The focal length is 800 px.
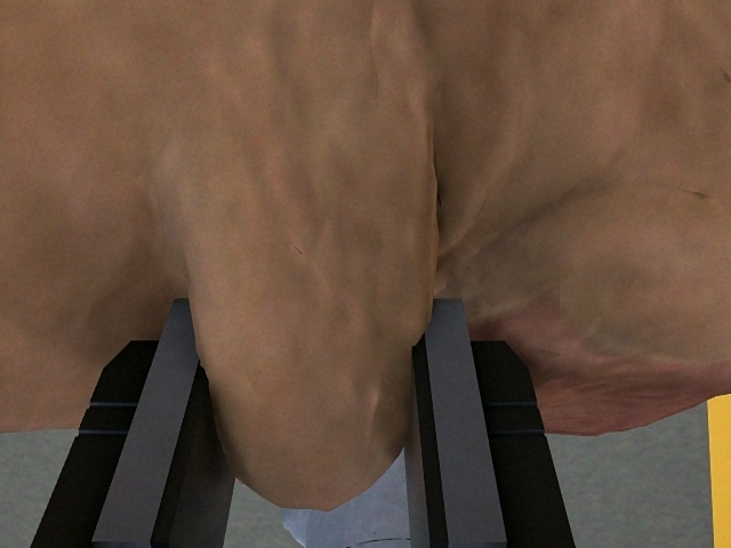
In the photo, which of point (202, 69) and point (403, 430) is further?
point (403, 430)

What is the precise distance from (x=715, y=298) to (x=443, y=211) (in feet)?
0.113

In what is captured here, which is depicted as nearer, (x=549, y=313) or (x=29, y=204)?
(x=29, y=204)

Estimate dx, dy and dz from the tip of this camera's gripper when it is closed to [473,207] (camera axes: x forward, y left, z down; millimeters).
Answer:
(0, -19, -23)

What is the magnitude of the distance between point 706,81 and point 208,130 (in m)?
0.060

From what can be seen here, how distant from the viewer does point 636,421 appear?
0.407ft

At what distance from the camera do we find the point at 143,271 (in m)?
0.090

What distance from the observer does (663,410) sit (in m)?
0.119

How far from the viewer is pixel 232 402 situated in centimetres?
8.4

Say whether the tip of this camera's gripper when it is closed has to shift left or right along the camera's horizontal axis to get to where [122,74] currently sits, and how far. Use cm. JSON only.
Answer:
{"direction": "left", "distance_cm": 1.7}

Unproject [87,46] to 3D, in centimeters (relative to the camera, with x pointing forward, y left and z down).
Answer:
(7.4, 2.6, -2.1)

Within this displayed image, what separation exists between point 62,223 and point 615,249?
0.204 ft

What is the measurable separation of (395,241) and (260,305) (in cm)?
1.6

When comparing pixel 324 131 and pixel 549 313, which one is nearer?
pixel 324 131

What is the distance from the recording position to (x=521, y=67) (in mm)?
90

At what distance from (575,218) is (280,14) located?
0.146 ft

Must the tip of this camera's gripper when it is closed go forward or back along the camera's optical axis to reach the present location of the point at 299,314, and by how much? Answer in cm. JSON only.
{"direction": "back", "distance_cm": 1.8}

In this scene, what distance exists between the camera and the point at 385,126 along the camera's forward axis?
81 millimetres

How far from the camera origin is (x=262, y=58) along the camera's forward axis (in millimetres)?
76

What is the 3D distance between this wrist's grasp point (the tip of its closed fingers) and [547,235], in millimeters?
34

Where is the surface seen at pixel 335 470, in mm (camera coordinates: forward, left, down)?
(89, 3, 22)

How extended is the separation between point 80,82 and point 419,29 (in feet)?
0.113

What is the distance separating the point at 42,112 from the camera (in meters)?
0.074

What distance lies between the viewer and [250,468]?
87mm

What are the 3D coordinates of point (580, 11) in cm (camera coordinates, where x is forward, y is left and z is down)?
(9.0, -2.4, -2.9)
